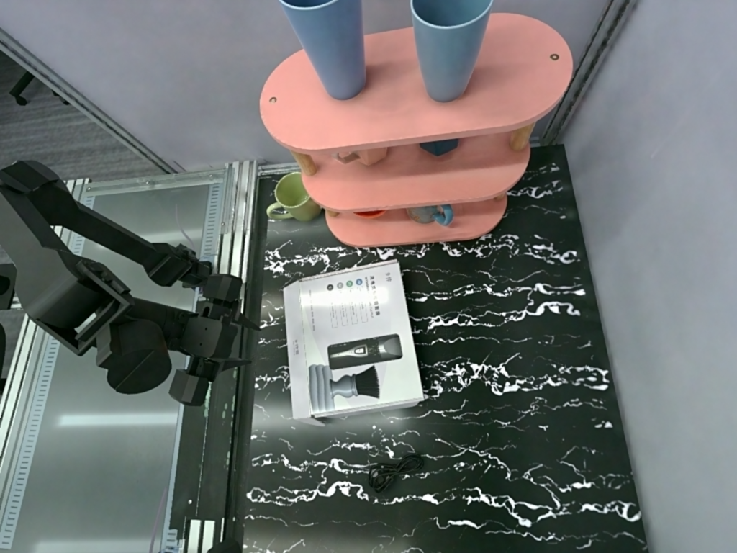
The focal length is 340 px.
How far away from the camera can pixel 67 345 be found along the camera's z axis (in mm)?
359

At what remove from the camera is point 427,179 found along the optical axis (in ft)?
1.910

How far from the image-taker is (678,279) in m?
0.466

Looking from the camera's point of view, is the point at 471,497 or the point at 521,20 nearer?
the point at 521,20

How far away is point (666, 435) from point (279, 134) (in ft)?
2.374

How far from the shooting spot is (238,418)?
2.386 feet

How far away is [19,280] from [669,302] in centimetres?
81.7

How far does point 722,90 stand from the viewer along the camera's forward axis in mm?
378

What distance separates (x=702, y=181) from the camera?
1.359 ft

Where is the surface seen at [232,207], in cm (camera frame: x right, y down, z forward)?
(-35.1, -17.7, 86.7)

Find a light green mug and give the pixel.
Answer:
(286, 191)

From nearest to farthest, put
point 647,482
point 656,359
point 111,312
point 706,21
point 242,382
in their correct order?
point 111,312
point 706,21
point 656,359
point 647,482
point 242,382

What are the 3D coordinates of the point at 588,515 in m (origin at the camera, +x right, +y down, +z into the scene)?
(0.375, 0.407, 0.574)

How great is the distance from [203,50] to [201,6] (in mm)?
83

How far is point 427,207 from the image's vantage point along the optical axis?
2.178ft

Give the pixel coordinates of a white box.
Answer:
[347,377]

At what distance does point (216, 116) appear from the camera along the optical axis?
0.768 m

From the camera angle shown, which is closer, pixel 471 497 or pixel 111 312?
pixel 111 312

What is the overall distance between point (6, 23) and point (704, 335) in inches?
45.62
